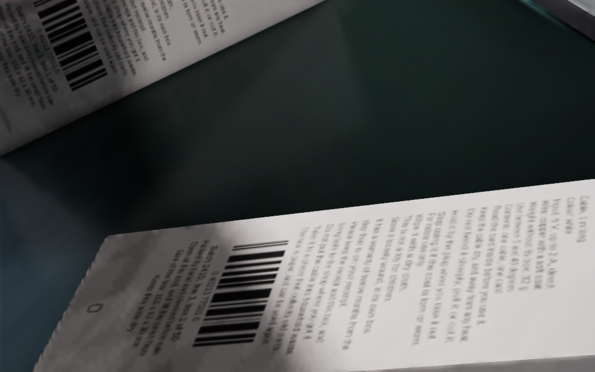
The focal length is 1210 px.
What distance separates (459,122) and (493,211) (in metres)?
0.100

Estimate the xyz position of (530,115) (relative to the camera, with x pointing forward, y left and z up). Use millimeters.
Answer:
(379, -73, 22)

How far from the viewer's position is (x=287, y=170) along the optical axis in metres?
0.394

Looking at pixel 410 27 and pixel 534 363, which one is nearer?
pixel 534 363

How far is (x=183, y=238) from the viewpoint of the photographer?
0.322 meters

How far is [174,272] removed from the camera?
30.9 centimetres

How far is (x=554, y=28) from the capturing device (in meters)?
0.422

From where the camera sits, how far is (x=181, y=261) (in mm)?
312

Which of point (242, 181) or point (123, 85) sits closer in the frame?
point (242, 181)

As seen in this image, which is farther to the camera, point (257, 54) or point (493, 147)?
point (257, 54)

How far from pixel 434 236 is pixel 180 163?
149 mm

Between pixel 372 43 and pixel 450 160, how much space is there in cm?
9.6

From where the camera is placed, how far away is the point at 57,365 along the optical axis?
0.952 ft

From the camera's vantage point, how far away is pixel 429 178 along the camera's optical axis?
0.366 m

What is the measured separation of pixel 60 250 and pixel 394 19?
6.26 inches

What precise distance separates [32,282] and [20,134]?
10.0 cm

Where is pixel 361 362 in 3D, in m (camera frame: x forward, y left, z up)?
(0.259, -0.014, -0.038)

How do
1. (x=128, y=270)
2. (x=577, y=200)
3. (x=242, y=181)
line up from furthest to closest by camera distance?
(x=242, y=181), (x=128, y=270), (x=577, y=200)

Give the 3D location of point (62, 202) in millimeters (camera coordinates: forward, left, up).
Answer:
(420, 81, -6)

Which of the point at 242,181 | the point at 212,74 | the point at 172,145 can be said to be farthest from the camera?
the point at 212,74

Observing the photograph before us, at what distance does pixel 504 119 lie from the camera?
381 millimetres

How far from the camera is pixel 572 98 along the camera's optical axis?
0.380m

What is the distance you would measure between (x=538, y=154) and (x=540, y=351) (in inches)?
4.84
